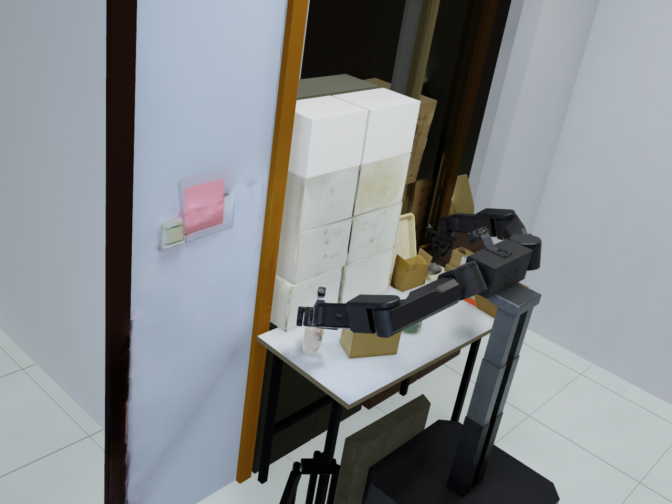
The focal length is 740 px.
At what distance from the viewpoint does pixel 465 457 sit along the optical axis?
2.838 m

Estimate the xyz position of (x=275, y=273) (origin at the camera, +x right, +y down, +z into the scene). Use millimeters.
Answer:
(-229, 83, 2828)

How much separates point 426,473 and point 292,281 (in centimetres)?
97.1

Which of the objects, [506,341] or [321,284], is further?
[321,284]

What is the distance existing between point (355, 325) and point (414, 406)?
1019 mm

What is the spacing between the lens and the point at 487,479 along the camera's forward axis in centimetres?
301.2

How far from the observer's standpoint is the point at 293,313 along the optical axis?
2.835m

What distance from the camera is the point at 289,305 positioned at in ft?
9.174

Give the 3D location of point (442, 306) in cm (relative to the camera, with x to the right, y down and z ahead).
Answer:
(33.8, 17.3, 234.1)

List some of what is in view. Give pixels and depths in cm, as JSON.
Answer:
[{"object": "black stand", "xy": [308, 468], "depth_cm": 278.5}, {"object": "white box", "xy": [329, 200], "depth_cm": 273.0}]

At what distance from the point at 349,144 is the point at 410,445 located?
4.317 feet

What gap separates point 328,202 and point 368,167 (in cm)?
22.5

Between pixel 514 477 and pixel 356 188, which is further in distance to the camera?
pixel 514 477

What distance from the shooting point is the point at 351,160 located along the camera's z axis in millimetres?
2725

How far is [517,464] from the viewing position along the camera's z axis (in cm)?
311.4

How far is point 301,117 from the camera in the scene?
2.519m

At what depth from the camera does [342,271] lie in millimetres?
2990

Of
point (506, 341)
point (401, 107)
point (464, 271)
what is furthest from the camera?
point (401, 107)
